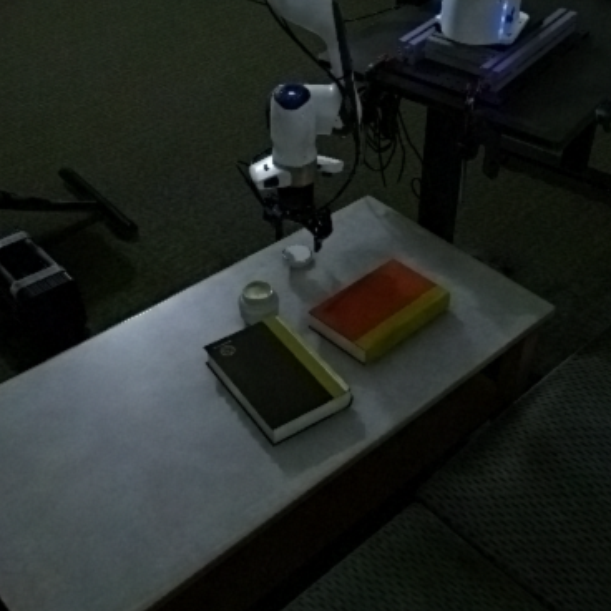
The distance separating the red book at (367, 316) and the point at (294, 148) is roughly 0.3 m.
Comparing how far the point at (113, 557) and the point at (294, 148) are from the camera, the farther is the point at (294, 148).
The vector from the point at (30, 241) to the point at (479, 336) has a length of 1.3 m.
